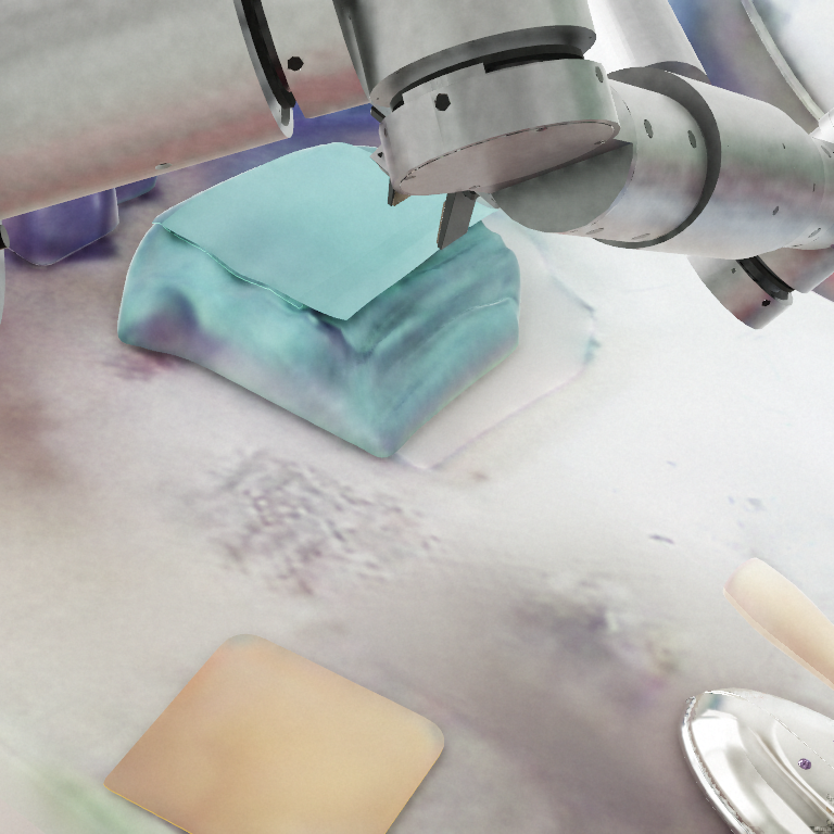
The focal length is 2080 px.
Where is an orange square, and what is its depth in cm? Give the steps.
Pixel: (218, 773)
Edges: (168, 705), (395, 819)
Span in the image = sqrt((395 - 168)^2 + (819 - 705)^2) = 254 px
Actual span ≈ 15.4 cm
Depth = focal length * actual span / span in the image = 2080 * 15.4 / 254 = 126.1 cm
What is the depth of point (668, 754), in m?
1.27
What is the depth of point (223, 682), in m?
1.27
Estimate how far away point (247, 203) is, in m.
1.56
